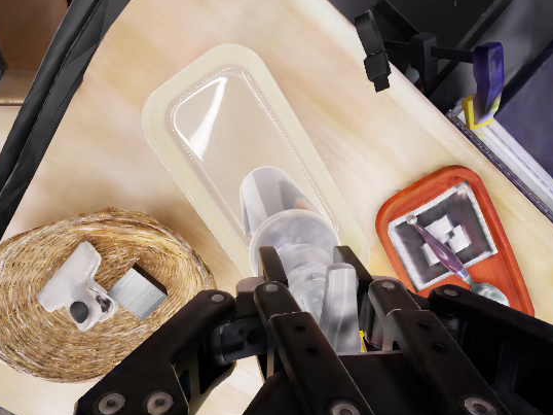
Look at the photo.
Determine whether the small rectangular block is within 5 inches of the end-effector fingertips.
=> no
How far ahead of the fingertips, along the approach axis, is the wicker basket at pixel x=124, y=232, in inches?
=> 6.3 inches
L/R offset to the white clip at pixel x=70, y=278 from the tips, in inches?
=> left 7.5 inches
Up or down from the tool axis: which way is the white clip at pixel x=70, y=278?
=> down
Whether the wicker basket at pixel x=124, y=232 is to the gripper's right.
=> no
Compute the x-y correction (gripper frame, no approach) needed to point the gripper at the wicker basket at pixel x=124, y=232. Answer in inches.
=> left 5.0 inches and down 1.5 inches
